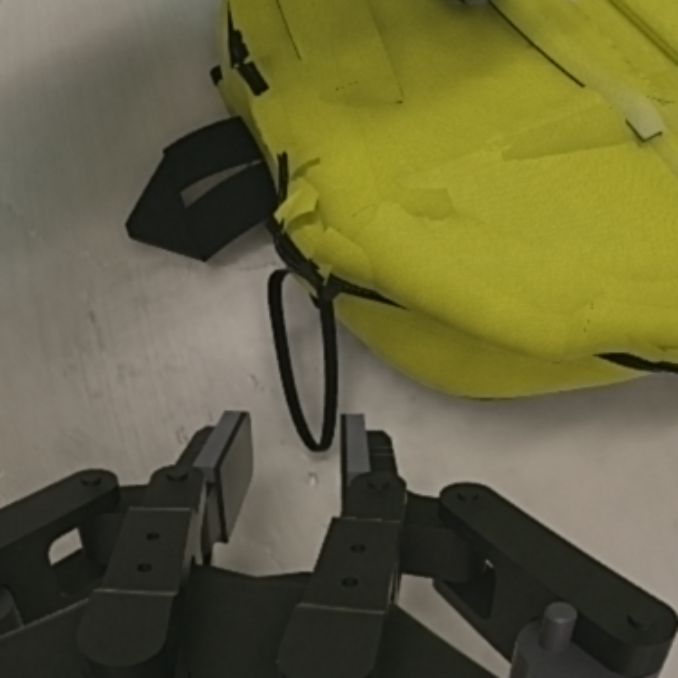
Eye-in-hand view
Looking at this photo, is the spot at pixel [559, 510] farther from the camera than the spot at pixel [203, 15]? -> no
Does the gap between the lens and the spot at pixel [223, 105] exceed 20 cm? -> yes
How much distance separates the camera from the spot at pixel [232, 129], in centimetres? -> 22.9 cm
